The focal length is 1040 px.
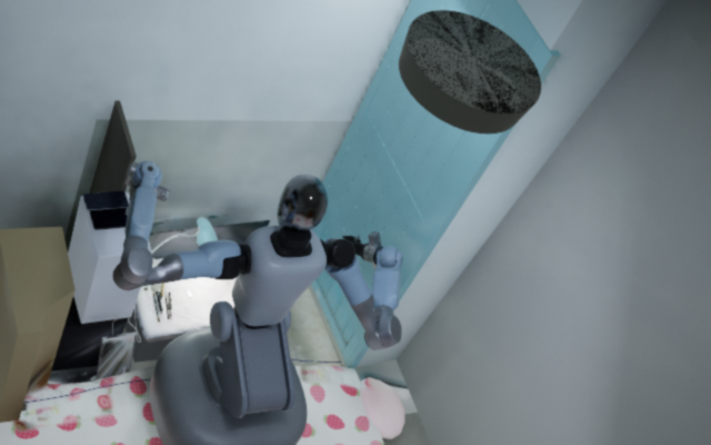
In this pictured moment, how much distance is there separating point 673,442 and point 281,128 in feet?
6.375

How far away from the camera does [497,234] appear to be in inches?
159.62

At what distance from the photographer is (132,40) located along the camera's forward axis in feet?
11.790

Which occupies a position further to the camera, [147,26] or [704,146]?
[147,26]

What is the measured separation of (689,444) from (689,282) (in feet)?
1.661

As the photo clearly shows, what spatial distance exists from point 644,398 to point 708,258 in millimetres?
544

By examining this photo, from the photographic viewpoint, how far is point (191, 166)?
13.925 feet

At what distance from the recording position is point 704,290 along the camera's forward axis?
315.8cm

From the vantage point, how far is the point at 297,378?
405.6 centimetres

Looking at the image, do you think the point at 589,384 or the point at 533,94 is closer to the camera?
the point at 533,94

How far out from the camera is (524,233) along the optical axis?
3904mm

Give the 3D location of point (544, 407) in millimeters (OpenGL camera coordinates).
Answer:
(699, -682, -3844)

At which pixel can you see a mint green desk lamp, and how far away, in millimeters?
(204, 231), 4094 millimeters

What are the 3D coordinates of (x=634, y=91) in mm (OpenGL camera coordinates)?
(906, 423, -3379)

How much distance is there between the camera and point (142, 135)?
157.28 inches

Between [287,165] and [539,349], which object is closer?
[539,349]

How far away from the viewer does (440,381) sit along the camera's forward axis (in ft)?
14.584

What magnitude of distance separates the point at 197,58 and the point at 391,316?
1.163 m
